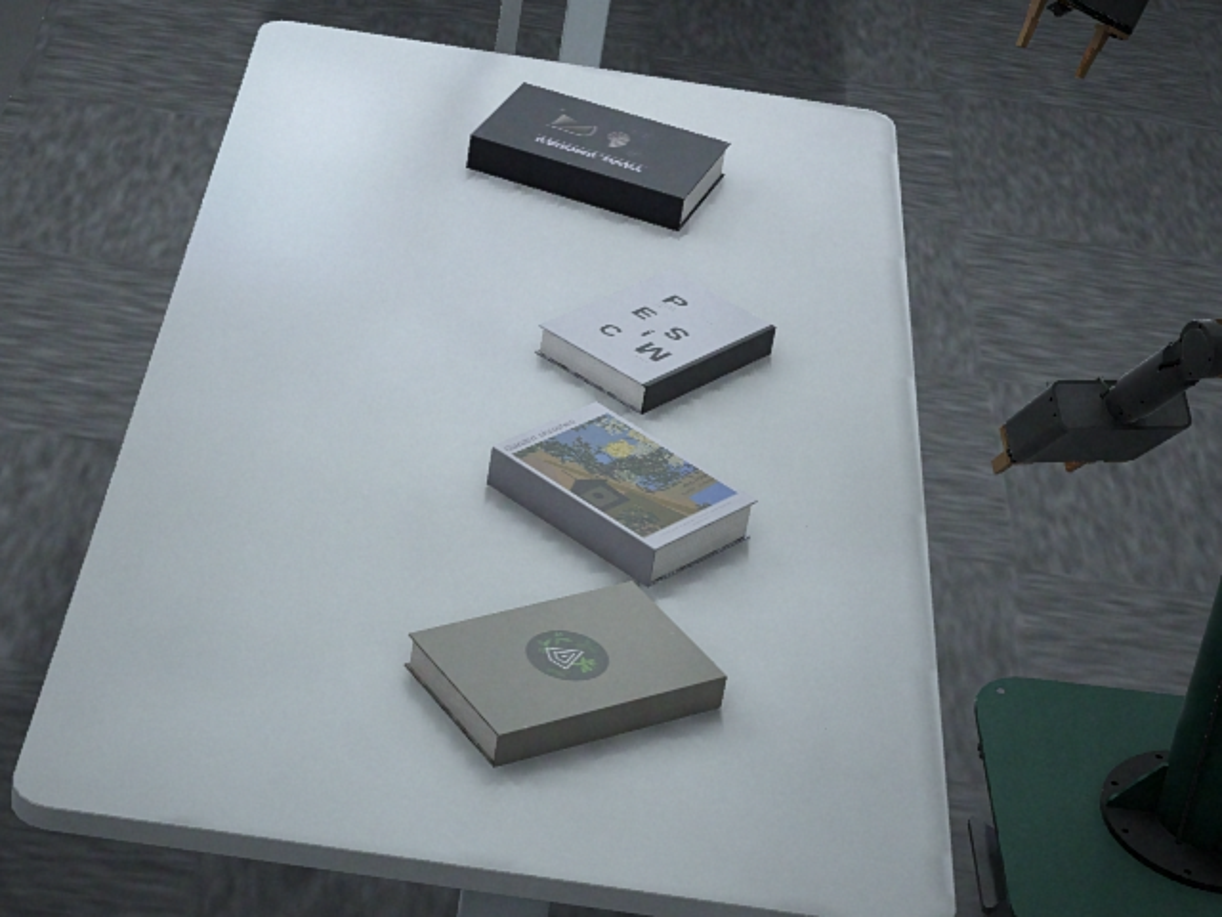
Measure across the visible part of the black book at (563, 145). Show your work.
Real size ≈ 27.8 cm
Endpoints: (483, 122), (711, 189)
Apparent size = √((711 − 483)² + (189 − 122)²) = 238 px
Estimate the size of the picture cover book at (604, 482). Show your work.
Real size ≈ 23.0 cm
Endpoints: (523, 433), (718, 553)
Apparent size = √((718 − 523)² + (553 − 433)²) = 229 px
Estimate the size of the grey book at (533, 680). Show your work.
Real size ≈ 24.7 cm
Endpoints: (437, 703), (694, 643)
Apparent size = √((694 − 437)² + (703 − 643)²) = 264 px
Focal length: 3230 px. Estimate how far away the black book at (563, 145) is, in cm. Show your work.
Distance = focal length × real size ÷ apparent size = 3230 × 27.8 ÷ 238 = 377.3 cm
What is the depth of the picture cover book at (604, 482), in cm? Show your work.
Distance = focal length × real size ÷ apparent size = 3230 × 23.0 ÷ 229 = 324.4 cm
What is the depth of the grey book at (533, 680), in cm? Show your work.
Distance = focal length × real size ÷ apparent size = 3230 × 24.7 ÷ 264 = 302.2 cm
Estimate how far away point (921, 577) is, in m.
3.16
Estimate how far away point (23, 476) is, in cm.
437.2
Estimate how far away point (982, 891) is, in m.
3.65
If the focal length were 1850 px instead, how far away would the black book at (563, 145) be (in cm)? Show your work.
Distance = focal length × real size ÷ apparent size = 1850 × 27.8 ÷ 238 = 216.1 cm
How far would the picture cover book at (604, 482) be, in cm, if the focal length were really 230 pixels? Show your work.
Distance = focal length × real size ÷ apparent size = 230 × 23.0 ÷ 229 = 23.1 cm
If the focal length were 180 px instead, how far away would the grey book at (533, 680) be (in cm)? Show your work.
Distance = focal length × real size ÷ apparent size = 180 × 24.7 ÷ 264 = 16.8 cm
